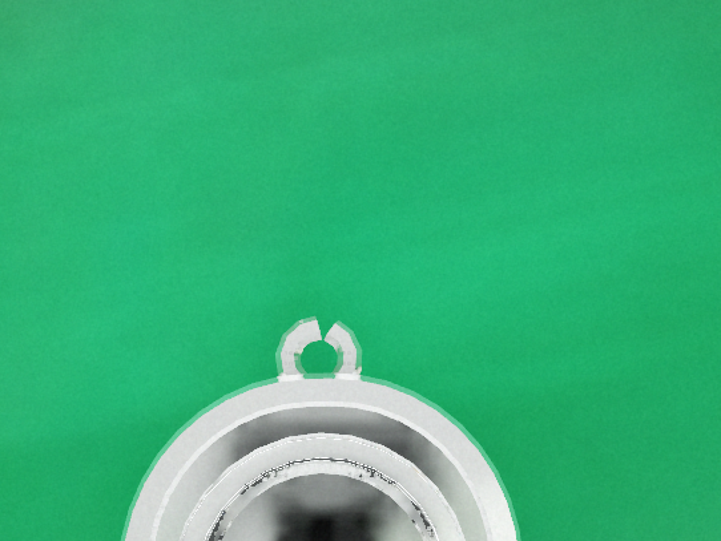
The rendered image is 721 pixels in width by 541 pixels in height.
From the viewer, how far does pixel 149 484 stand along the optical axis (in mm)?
80

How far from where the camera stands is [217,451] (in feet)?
0.268

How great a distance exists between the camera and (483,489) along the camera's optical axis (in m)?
0.081

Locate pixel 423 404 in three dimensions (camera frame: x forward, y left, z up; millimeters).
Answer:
(83, -6, -12)

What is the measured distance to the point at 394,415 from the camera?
82 millimetres

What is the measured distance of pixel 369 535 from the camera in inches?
3.15

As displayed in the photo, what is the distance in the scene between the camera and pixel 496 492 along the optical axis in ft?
0.266

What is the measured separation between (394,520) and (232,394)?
1.9cm

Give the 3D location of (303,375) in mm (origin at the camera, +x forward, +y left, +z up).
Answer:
(84, 5, -10)

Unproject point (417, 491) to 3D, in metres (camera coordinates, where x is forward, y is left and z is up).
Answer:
(0.080, -0.005, -0.020)

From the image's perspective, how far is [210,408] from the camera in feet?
0.270

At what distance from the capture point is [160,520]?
80mm

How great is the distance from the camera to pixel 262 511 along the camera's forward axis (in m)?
0.080
